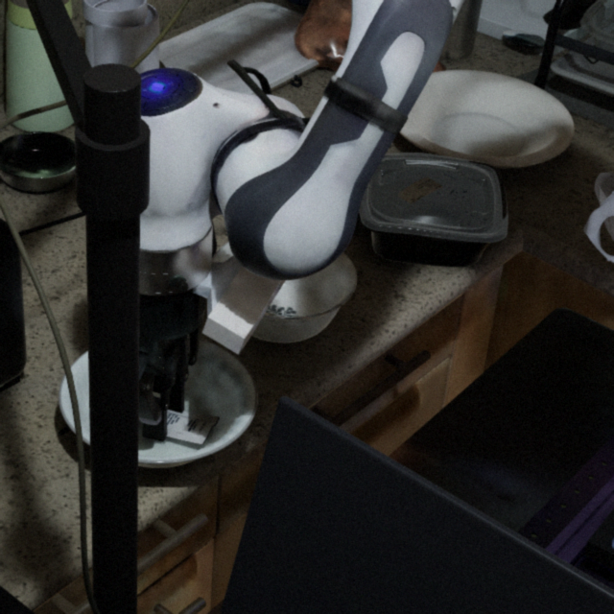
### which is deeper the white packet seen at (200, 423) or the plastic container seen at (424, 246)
The plastic container, I'd say.

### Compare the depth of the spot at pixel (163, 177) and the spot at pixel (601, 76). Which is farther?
the spot at pixel (601, 76)

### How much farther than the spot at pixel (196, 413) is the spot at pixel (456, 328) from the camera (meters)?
The gap is 0.33 meters.

